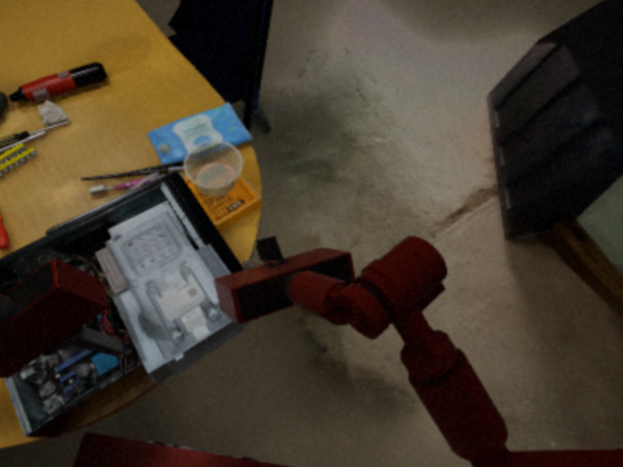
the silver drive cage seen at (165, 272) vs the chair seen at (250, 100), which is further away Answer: The chair.
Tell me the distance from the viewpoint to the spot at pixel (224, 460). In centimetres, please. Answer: ~102.3 cm.
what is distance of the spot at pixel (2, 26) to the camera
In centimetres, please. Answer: ~101.3 cm.
